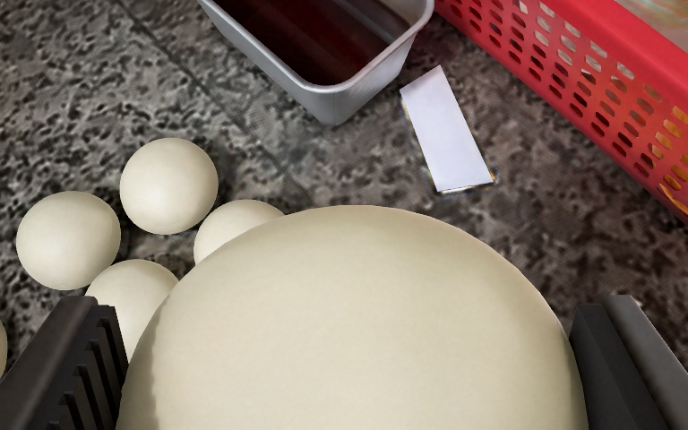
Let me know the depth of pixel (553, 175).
About 13.7 inches.
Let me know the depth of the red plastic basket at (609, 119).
About 12.6 inches.
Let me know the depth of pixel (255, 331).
About 3.0 inches.
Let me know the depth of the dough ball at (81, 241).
About 12.6 inches.
